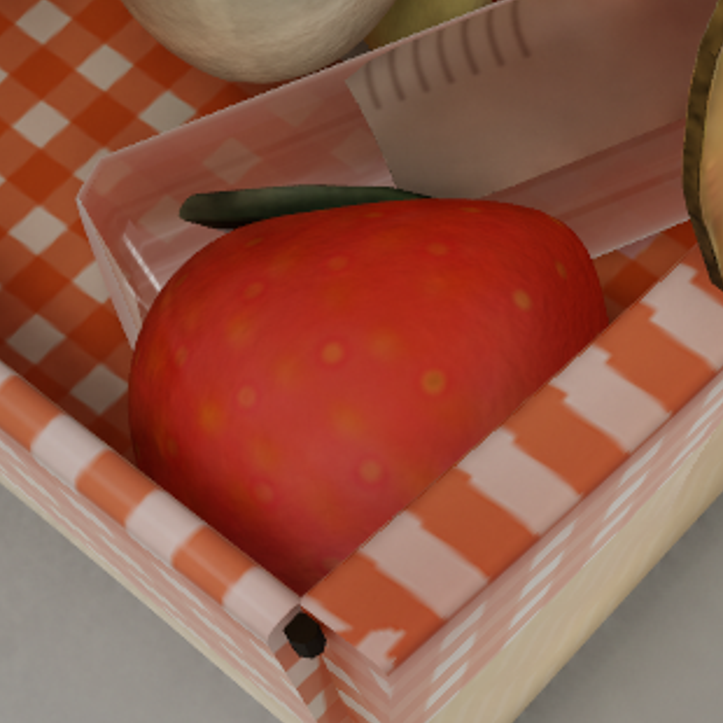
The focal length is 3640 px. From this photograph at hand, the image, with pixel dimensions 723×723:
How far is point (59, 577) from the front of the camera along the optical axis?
0.413m

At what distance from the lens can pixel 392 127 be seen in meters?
0.398

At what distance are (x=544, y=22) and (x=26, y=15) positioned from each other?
0.255 feet

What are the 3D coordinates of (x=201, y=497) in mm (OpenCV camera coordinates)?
(-16, 14, 368)

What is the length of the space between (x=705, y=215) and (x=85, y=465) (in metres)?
0.056

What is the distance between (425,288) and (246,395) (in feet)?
0.068

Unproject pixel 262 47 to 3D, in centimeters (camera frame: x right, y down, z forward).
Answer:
(-1.1, -3.5, 40.5)

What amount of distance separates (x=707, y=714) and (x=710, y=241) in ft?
0.345

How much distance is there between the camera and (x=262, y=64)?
0.408 m

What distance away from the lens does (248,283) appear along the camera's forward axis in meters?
0.368

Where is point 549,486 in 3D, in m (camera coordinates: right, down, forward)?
(0.016, 0.010, 0.301)

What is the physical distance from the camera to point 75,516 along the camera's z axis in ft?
1.065

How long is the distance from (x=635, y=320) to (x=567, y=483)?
0.017m

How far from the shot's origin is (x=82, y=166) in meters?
0.438

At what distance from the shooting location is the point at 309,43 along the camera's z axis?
40.5 centimetres

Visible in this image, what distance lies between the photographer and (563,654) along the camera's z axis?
392 mm

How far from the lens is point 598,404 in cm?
30.5
